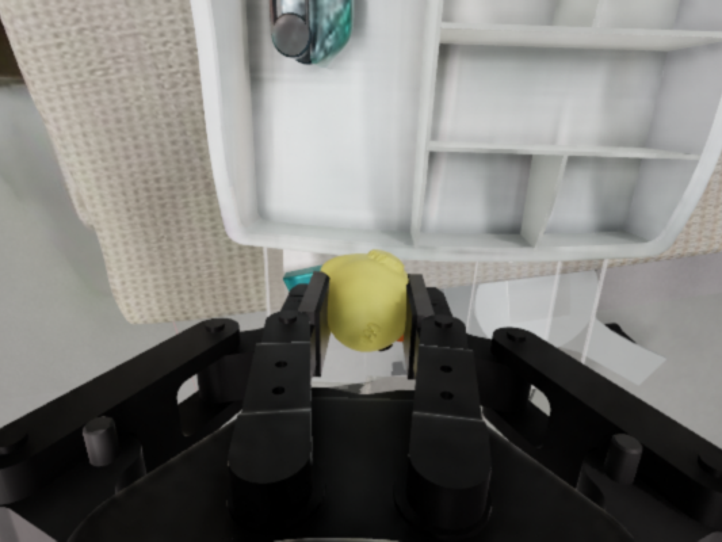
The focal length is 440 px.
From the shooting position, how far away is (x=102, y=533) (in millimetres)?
62

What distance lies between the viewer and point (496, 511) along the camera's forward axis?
6.6cm

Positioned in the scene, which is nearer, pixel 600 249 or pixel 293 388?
pixel 293 388

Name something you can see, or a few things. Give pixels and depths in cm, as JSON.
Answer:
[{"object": "yellow rubber duck", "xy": [365, 305], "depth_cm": 13.8}]

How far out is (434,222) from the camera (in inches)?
9.17

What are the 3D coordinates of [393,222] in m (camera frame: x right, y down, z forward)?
(0.017, -0.025, 0.233)

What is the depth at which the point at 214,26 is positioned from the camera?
16.7cm

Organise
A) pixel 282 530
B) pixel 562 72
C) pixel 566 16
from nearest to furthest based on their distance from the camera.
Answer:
pixel 282 530 → pixel 566 16 → pixel 562 72

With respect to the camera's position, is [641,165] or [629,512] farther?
[641,165]

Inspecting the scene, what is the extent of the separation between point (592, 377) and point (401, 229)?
0.483ft

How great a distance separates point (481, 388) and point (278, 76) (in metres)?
0.17

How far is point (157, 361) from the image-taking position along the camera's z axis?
0.330 ft

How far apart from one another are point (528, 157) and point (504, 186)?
0.058 ft

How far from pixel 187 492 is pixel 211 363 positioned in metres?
0.04

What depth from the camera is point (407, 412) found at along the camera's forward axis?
0.09 metres

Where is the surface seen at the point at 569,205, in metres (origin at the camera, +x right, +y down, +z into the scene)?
(0.109, -0.034, 0.228)

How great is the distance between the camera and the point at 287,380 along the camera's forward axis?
0.09m

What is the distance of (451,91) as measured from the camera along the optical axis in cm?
21.1
